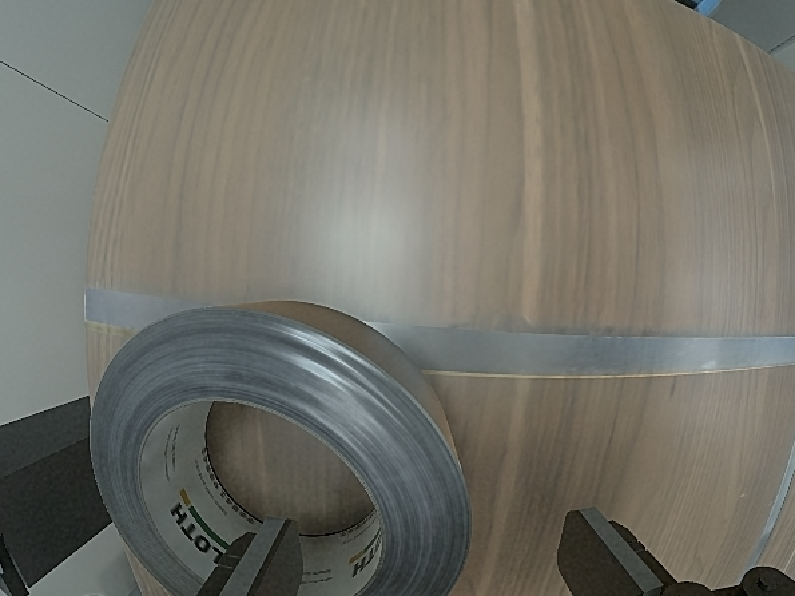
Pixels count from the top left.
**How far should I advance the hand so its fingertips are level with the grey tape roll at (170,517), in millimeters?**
20mm.

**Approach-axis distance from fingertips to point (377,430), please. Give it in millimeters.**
10mm.

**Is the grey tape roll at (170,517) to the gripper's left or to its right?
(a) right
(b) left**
b

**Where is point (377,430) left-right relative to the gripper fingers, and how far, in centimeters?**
1.5cm left.

